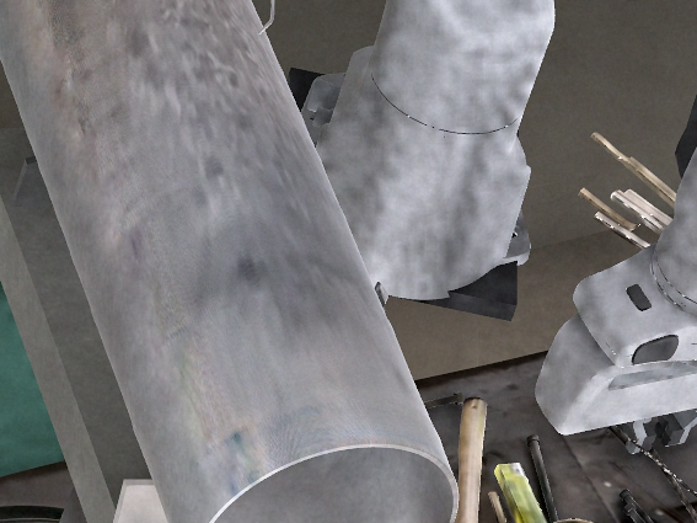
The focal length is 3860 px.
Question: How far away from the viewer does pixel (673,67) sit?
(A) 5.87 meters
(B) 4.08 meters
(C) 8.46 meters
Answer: B

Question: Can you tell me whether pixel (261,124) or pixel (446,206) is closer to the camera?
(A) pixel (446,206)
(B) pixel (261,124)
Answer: B

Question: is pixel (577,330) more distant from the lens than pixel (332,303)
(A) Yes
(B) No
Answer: A

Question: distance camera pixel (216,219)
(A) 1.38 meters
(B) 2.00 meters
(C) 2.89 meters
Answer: B

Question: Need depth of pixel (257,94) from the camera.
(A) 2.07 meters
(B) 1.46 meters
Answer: A

